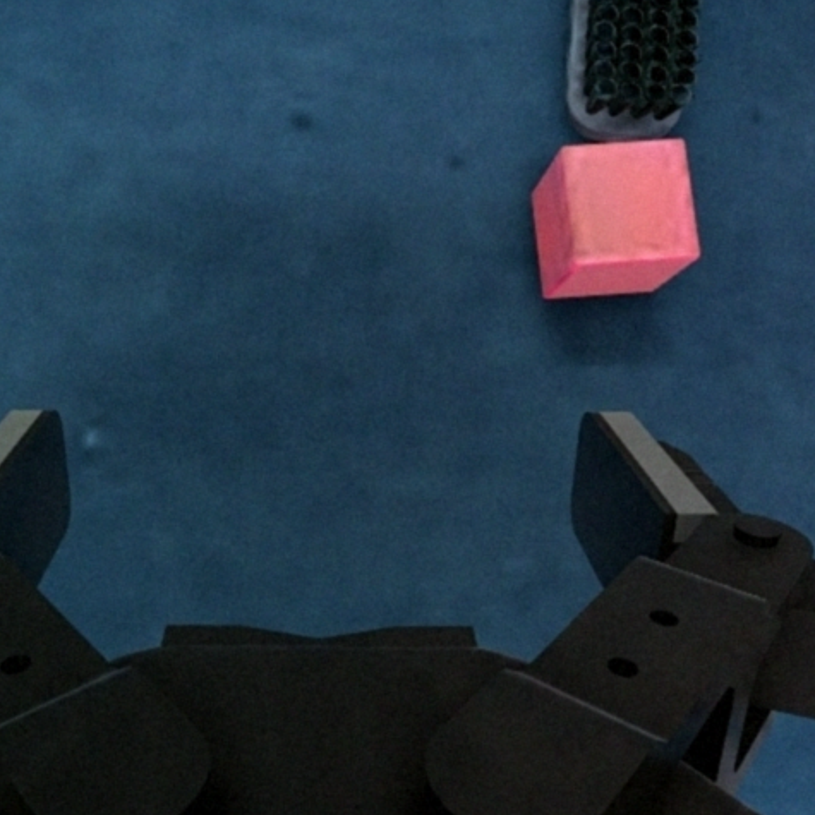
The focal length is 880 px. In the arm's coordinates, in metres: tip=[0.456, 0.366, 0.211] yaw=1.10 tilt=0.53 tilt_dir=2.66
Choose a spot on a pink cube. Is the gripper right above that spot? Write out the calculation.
Pink cube: pixel (611, 235)
Spot straight below the gripper: (317, 488)
Offset right in the image ≈ 0.083 m
Offset up in the image ≈ 0.069 m
Image right, in the arm's axes = (cos(yaw), sin(yaw)) = (cos(1.10), sin(1.10)) = (0.454, 0.891)
Image up, in the arm's axes = (-sin(yaw), cos(yaw)) = (-0.891, 0.454)
Move = offset right · image right + offset up · image up = 0.083 · (0.454, 0.891) + 0.069 · (-0.891, 0.454) = (-0.024, 0.105) m
Target = tip + move = (0.456, 0.366) + (-0.024, 0.105) = (0.432, 0.471) m
Length of the move = √((-0.024)² + 0.105²) = 0.108 m
Lined up (within 0.02 m)? 0.108 ≥ 0.02, so no
